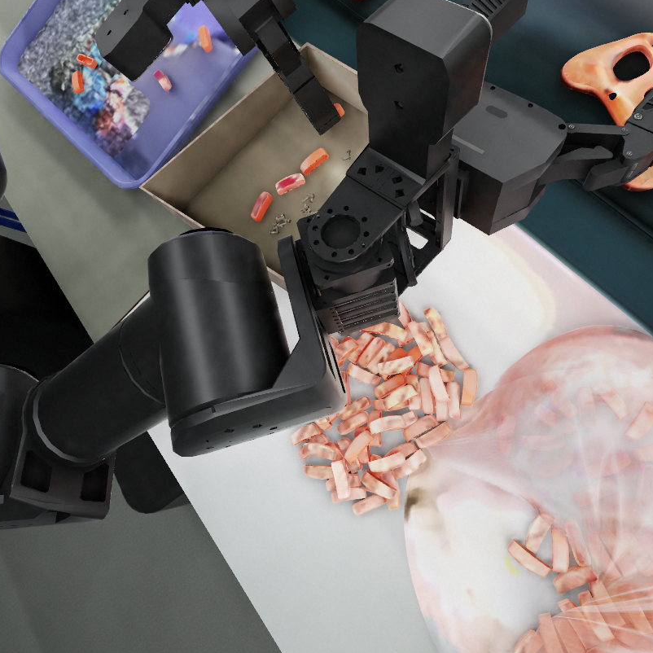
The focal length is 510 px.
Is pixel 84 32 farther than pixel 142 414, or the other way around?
pixel 84 32

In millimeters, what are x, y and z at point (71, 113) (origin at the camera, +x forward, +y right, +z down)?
(699, -365, -304)

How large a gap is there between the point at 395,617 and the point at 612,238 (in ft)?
1.25

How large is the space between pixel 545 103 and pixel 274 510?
472mm

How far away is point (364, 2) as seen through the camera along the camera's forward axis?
57.9 centimetres

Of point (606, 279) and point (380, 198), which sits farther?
point (606, 279)

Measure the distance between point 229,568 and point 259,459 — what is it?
919mm

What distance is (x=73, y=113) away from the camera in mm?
697

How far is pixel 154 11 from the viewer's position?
0.35 meters

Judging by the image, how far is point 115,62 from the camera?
36.0 centimetres

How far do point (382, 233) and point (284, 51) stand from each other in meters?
0.25

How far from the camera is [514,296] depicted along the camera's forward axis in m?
0.48

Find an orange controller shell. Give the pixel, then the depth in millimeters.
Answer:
(588,63), 463 millimeters

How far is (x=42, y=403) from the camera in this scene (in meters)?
0.37

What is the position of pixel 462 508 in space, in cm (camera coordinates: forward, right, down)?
(45.9, 11.7, 15.8)

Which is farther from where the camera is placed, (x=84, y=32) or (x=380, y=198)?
(x=84, y=32)

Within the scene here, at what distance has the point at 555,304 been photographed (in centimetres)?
46.4

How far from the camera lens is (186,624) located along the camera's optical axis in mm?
1308
